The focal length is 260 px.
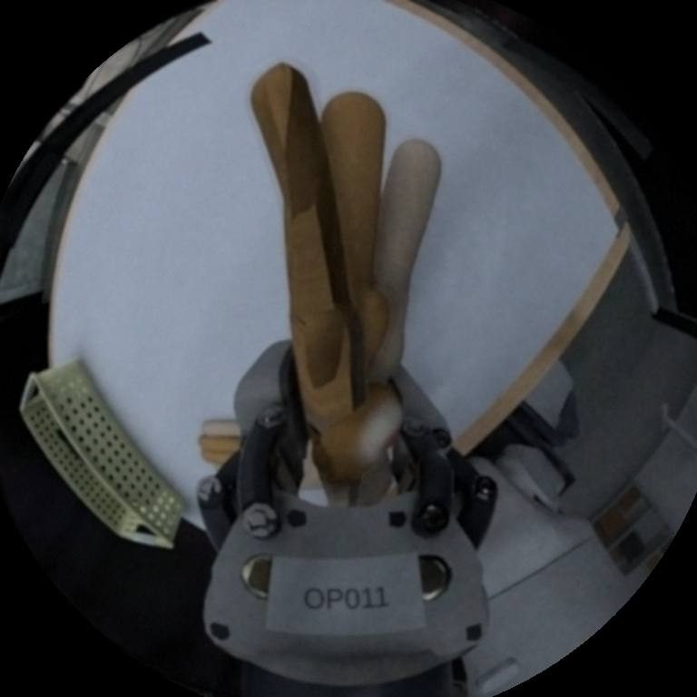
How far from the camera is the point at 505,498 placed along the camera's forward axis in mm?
224

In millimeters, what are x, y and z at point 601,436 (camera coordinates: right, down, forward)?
(1669, 578, 1062)

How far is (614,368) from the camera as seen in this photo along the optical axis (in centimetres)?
88.4

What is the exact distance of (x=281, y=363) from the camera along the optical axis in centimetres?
8.8

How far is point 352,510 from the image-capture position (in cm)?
5.9

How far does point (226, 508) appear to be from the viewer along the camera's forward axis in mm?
63

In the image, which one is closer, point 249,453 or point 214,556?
point 249,453

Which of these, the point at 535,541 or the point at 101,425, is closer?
the point at 535,541

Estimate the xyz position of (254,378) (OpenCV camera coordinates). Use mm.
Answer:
(-32, 10, 83)

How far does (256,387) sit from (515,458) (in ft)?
1.171

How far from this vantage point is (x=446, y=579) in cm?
4.2

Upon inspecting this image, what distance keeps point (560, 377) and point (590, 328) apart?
647 millimetres

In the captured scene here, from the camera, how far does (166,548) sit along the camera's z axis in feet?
1.997

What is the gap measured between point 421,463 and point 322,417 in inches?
1.32

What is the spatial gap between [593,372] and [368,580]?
149.1cm

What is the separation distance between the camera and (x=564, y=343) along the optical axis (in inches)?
8.74

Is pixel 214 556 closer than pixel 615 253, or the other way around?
pixel 615 253
